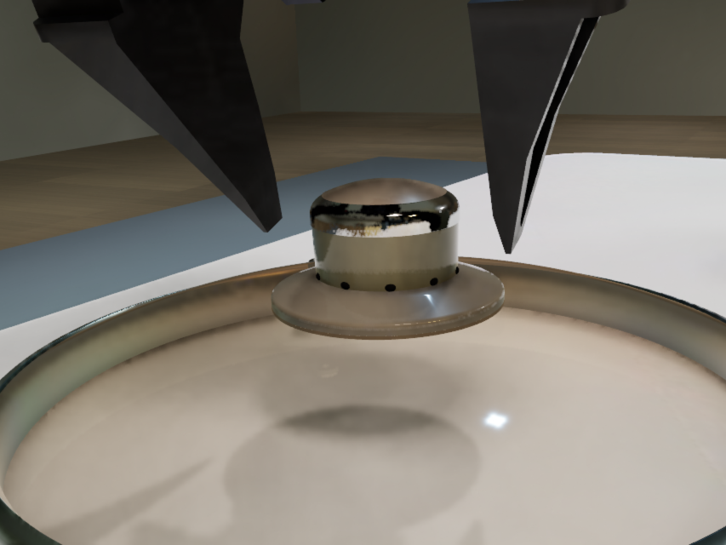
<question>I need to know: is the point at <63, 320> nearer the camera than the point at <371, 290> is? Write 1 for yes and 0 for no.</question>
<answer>0</answer>
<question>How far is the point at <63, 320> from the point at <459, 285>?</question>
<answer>around 21 cm</answer>
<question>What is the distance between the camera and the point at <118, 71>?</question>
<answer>around 22 cm</answer>
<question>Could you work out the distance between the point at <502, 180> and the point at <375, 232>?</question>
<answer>around 4 cm</answer>
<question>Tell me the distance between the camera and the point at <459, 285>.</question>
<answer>around 23 cm</answer>
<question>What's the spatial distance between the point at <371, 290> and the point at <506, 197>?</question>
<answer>around 5 cm</answer>
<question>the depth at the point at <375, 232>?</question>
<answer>around 22 cm</answer>
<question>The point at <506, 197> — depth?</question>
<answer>around 20 cm</answer>
